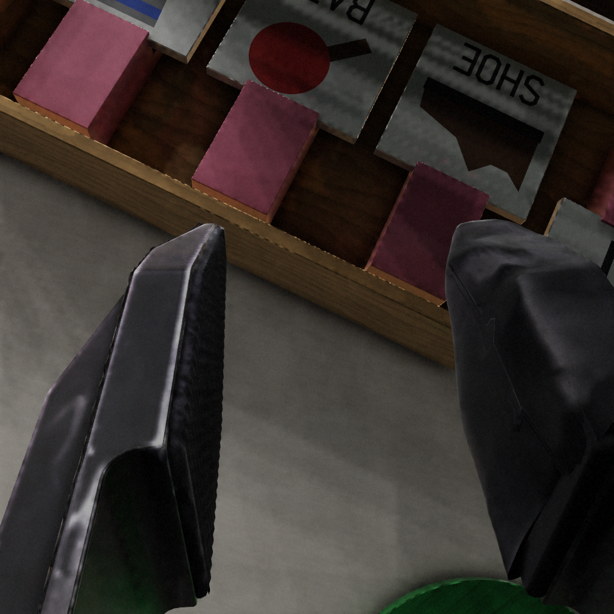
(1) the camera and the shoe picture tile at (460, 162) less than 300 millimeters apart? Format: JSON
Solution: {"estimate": true}
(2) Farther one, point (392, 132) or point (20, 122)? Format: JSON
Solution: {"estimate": "point (392, 132)"}
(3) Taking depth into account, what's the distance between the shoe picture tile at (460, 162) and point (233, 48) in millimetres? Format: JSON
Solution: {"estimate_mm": 71}
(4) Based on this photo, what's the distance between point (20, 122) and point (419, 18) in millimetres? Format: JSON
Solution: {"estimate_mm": 125}
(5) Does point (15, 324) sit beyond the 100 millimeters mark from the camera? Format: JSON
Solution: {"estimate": true}
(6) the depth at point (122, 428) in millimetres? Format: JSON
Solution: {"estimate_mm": 55}
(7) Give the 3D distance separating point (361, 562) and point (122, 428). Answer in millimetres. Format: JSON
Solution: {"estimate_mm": 133}
